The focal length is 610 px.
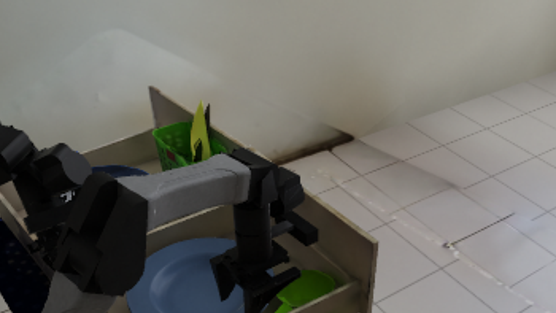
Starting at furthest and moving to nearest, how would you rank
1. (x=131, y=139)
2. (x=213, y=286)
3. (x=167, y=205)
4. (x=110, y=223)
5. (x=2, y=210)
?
(x=131, y=139), (x=2, y=210), (x=213, y=286), (x=167, y=205), (x=110, y=223)

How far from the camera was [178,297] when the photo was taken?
112.1cm

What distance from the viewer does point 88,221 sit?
75.9 centimetres

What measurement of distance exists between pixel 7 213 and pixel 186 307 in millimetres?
437

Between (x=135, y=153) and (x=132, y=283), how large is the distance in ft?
2.534

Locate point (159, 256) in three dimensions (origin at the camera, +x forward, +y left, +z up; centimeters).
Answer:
(117.7, 22.4, -19.1)

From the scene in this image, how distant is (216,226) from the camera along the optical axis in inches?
49.73

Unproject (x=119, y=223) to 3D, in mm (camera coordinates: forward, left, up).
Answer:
(721, 180, -78)

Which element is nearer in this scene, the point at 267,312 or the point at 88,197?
the point at 88,197

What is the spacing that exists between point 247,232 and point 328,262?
230 millimetres

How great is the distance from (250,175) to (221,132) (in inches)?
17.48

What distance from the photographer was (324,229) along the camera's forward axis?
1096 millimetres

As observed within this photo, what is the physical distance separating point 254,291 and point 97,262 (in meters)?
0.285

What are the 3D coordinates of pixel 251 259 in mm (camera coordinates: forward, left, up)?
(968, 42, -164)

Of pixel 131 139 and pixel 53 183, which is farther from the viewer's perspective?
pixel 131 139

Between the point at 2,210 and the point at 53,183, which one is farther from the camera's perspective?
the point at 2,210

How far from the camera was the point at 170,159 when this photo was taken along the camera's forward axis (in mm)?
1316

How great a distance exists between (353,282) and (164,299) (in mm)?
346

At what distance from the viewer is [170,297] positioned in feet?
3.678

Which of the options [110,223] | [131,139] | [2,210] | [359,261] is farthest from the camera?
[131,139]

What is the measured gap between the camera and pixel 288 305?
107.5cm

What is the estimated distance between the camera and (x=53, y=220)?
942mm

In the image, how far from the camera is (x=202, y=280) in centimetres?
115.8
